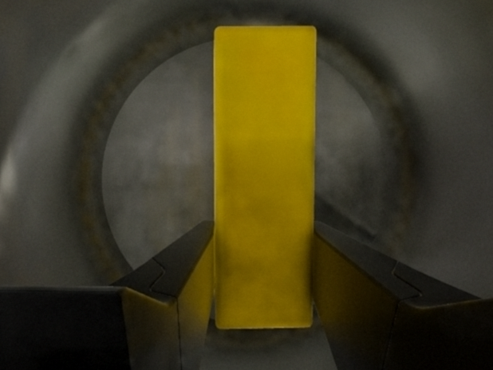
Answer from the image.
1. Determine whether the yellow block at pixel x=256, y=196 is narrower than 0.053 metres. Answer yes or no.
Yes.
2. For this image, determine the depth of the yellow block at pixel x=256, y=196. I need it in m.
It's about 0.096 metres away.
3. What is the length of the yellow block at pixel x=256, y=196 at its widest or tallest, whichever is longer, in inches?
My estimate is 3.2 inches.
